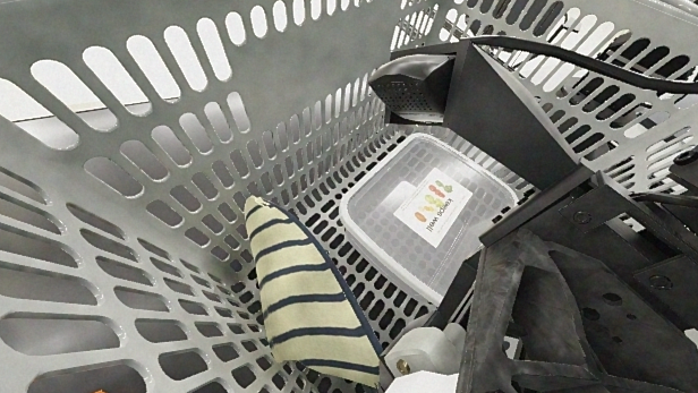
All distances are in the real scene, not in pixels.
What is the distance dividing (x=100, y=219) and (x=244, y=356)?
10.8 cm

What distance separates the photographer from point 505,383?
0.189ft

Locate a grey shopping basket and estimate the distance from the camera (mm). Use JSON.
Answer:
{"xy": [325, 45], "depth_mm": 194}

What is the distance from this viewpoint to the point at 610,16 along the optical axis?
0.24 m

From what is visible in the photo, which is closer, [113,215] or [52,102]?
[52,102]

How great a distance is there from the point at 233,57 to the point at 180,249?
145 mm

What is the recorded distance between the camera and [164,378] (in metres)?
0.08

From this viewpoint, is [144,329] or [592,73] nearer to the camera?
[144,329]

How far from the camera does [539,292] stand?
0.08 meters

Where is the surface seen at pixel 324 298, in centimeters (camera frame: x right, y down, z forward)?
(-1.7, 6.9, 16.0)

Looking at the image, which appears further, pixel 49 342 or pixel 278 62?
pixel 49 342

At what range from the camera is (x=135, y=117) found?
4.63 inches

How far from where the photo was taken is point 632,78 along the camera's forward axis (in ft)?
0.24

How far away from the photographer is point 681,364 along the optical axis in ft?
0.23

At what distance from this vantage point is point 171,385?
0.249 ft

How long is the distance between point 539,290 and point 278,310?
140mm

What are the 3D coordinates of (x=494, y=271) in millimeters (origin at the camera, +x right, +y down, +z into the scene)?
(50, 26, 83)

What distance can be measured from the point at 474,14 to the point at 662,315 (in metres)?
0.34
